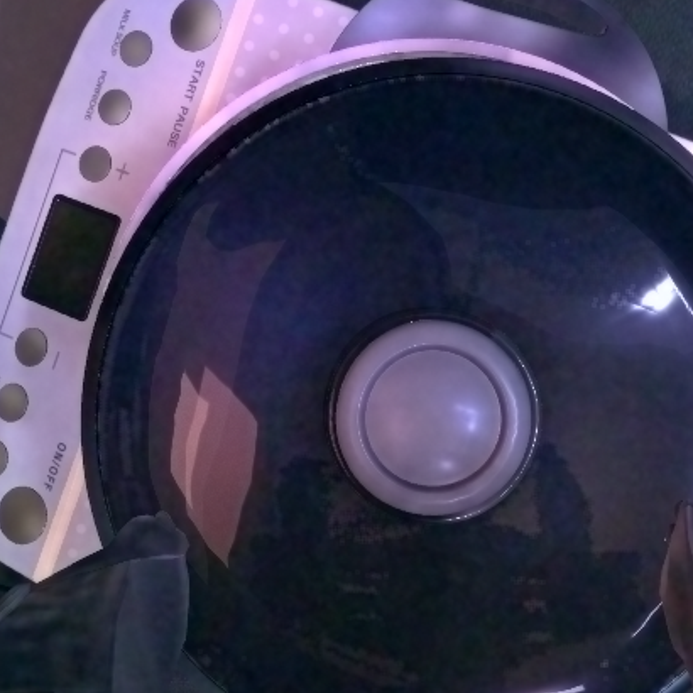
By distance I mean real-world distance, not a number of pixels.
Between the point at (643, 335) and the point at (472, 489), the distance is 38 mm.
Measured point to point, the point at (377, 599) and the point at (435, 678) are 15 mm apart.
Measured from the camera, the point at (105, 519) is 146 mm away.
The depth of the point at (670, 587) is 82 mm.
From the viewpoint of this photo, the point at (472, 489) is 116 mm away.
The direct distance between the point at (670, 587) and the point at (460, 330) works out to 47 mm.
